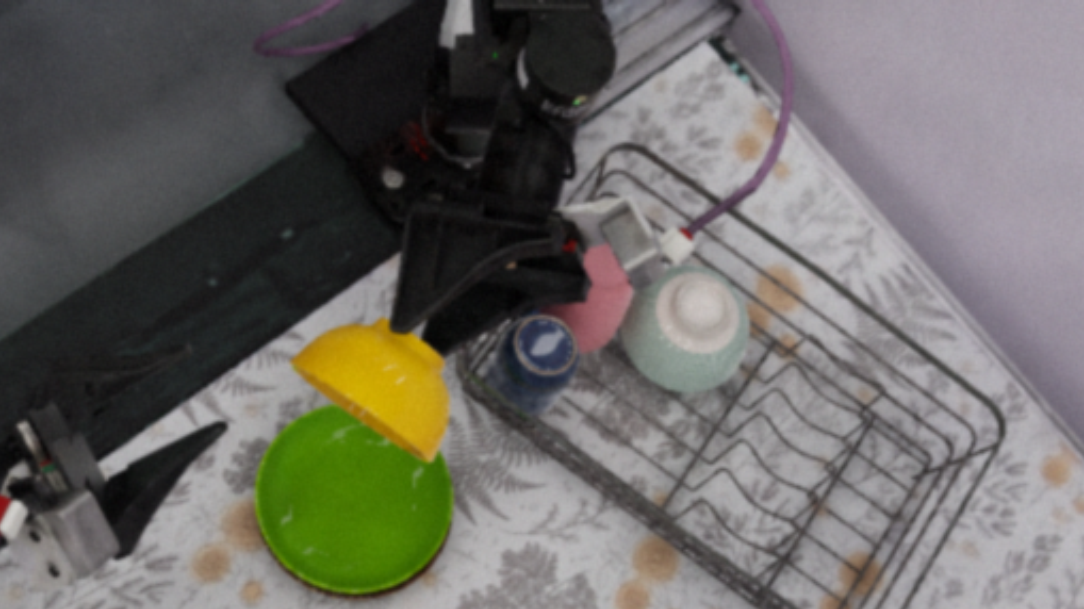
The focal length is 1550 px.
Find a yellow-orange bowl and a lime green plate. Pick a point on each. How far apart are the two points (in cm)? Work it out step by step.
Yellow-orange bowl: pixel (399, 403), depth ≈ 96.1 cm
Lime green plate: pixel (395, 522), depth ≈ 121.8 cm
Difference across the image ≈ 10.0 cm
Depth difference = 121.8 - 96.1 = 25.7 cm
Total distance = √(difference across the image² + depth difference²) = √(10.0² + 25.7²) = 27.6 cm
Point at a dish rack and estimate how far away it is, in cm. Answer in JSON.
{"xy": [627, 492], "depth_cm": 116.9}
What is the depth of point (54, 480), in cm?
84.8
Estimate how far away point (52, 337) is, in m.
1.20
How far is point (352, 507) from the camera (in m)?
1.21
